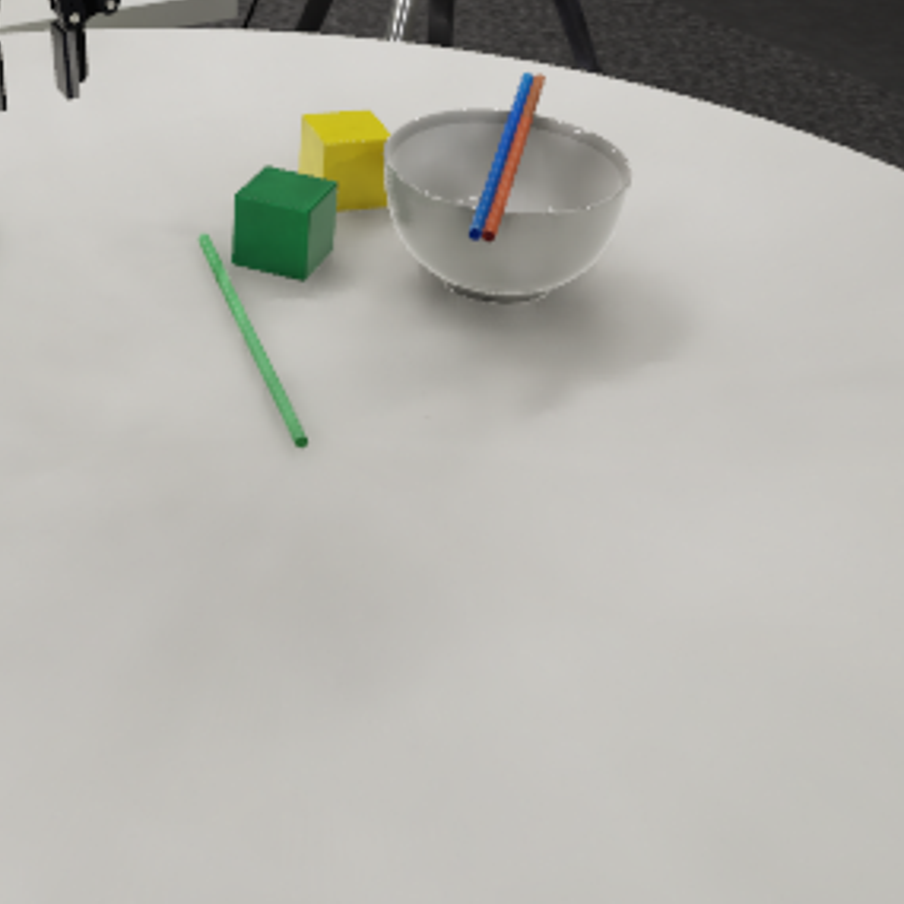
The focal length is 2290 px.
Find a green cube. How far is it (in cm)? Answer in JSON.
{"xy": [299, 242], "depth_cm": 140.3}
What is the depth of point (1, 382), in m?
1.27
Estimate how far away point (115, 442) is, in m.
1.23
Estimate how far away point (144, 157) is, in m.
1.55
